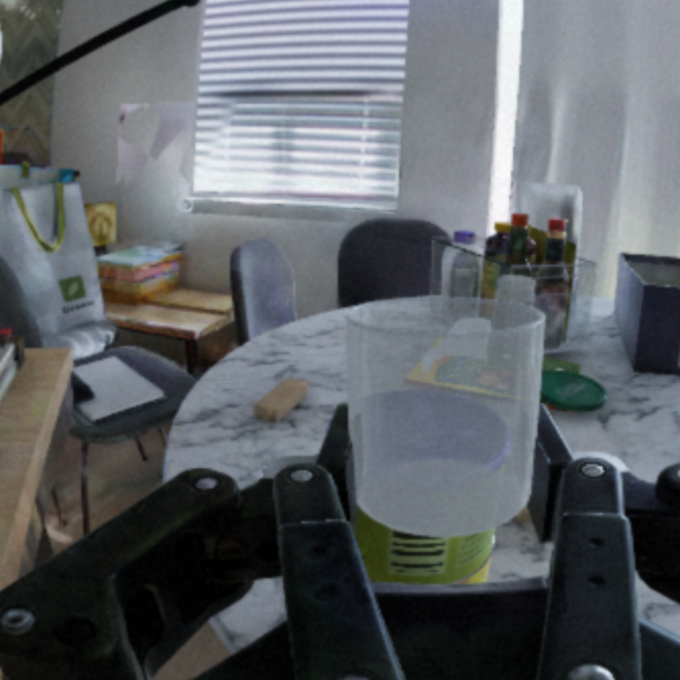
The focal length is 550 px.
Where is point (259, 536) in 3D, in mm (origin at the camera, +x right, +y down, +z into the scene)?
(-16, 38, 102)

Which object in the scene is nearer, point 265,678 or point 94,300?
point 265,678

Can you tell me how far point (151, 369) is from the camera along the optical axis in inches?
55.39

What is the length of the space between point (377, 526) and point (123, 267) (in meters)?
1.917

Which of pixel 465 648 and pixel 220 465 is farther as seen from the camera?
pixel 220 465

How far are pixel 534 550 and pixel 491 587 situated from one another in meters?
0.299

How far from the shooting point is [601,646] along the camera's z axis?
5.3 centimetres

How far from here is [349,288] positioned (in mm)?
1922

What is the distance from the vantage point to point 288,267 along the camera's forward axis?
1.401 metres

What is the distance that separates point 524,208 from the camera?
2.771 feet

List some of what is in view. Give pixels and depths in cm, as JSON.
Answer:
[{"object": "measuring cup", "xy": [483, 365], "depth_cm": 10.3}]

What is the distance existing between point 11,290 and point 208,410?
620 millimetres

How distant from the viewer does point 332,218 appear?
1.997 metres

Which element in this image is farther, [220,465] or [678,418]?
[678,418]

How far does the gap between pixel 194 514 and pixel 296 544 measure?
0.085 feet

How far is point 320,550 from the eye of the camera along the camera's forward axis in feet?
0.255

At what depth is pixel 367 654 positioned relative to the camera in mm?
57

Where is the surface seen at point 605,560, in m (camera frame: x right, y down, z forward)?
(0.036, 0.033, 0.067)
